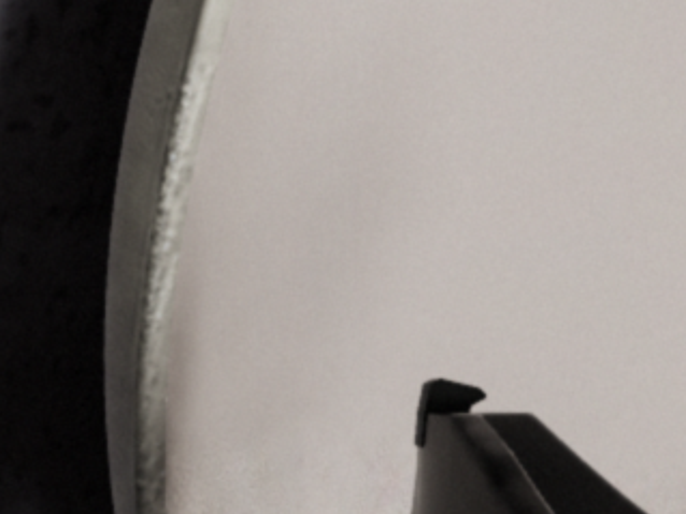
Operator: Distance from camera: which is greater, point (x=205, y=93) or point (x=379, y=353)?
Robot: Between point (x=379, y=353) and point (x=205, y=93), the one that lies farther from the camera is point (x=379, y=353).
Operator: How far away from the viewer does point (x=629, y=293) sit?
Robot: Point (x=629, y=293) sits 21.2cm from the camera.
Operator: For point (x=601, y=508) and point (x=265, y=175), whose distance to the camera is larger?
Robot: Of point (x=601, y=508) and point (x=265, y=175), the one with the larger depth is point (x=265, y=175).
Operator: Where along the depth axis is point (x=631, y=257), counting from the camera?
Robot: From where the picture was taken, point (x=631, y=257) is about 20.9cm away.
Operator: From the camera, how far is point (x=297, y=401)?
Robot: The distance from the camera to point (x=297, y=401) is 17.7cm.
Operator: Measure the straight-line distance from point (x=297, y=401) to point (x=205, y=93).
Robot: A straight line from point (x=297, y=401) to point (x=205, y=93) would be 6.2cm long.
